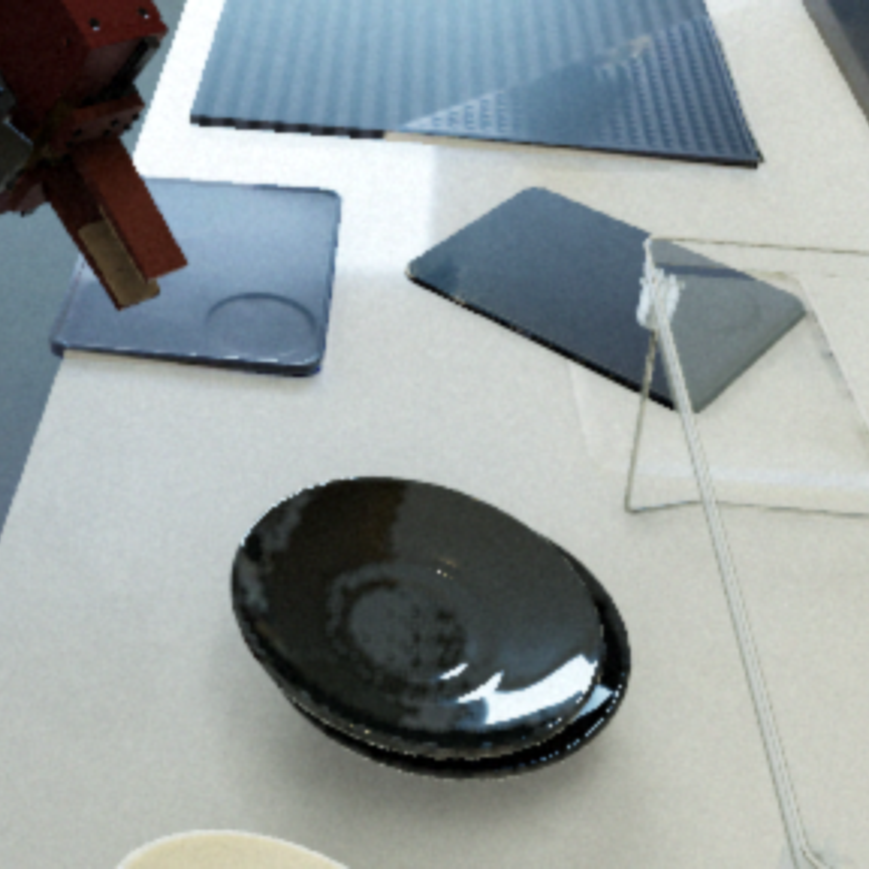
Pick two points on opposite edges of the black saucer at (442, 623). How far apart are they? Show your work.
Real size ≈ 15.2 cm
Edges: (238, 546), (594, 688)
Size in the image = sqrt((594 - 238)^2 + (688 - 546)^2) = 383 px
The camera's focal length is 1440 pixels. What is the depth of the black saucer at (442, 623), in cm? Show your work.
Distance from the camera = focal length * real size / size in the image = 1440 * 15.2 / 383 = 57.1 cm
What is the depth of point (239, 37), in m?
1.085
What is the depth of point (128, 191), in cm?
61.9
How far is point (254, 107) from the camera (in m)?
0.996
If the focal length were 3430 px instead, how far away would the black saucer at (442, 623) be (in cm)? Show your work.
Distance from the camera = focal length * real size / size in the image = 3430 * 15.2 / 383 = 136.1 cm
